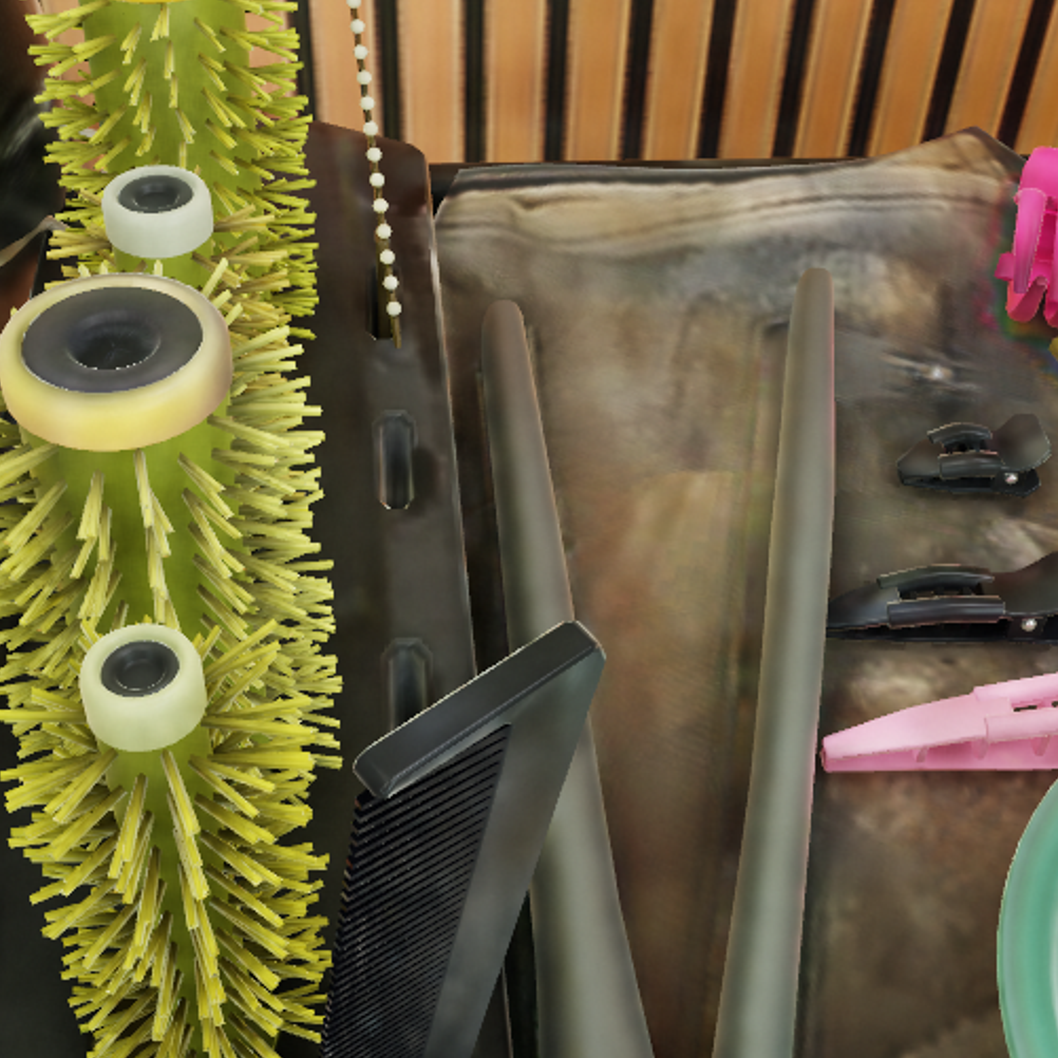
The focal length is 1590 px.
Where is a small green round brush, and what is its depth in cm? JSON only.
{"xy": [146, 765], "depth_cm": 18.3}
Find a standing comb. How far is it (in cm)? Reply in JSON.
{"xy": [402, 989], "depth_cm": 17.4}
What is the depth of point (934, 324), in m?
0.42
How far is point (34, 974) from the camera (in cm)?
24.5
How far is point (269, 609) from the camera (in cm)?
24.3
